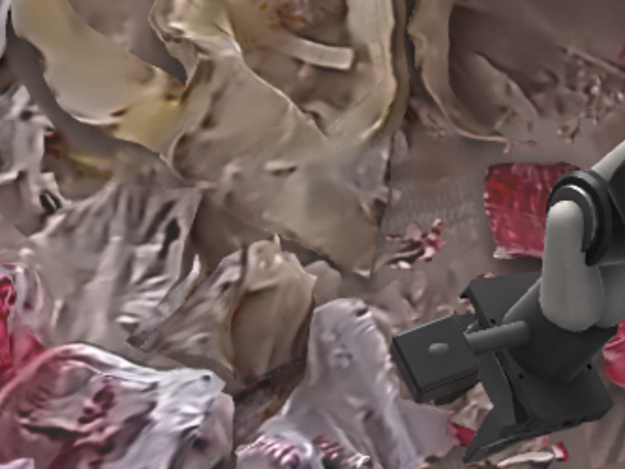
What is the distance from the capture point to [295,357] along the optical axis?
282.4 centimetres

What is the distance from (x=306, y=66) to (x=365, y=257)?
132mm

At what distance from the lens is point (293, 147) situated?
2.864 m

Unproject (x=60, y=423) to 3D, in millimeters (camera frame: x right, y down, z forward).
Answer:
(-157, 118, 2805)

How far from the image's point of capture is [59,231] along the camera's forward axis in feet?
9.447

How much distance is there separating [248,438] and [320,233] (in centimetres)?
14.9

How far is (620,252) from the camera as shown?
8.740 ft

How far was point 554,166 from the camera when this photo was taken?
2850 mm

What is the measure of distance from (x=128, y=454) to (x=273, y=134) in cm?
22.8

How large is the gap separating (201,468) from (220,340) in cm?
8.2

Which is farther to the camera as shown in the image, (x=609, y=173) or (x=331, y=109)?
(x=331, y=109)

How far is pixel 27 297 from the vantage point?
2.840m

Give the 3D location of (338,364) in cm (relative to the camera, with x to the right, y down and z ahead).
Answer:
(1.7, 8.3, 283.7)

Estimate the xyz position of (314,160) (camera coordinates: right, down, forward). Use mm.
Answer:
(1, -48, 2870)

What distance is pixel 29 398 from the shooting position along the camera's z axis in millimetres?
2809

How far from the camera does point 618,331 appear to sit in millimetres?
2826

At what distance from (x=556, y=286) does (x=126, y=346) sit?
319mm

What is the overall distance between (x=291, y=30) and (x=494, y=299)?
0.263 metres

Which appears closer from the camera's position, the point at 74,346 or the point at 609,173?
the point at 609,173

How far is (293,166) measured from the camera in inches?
113.15
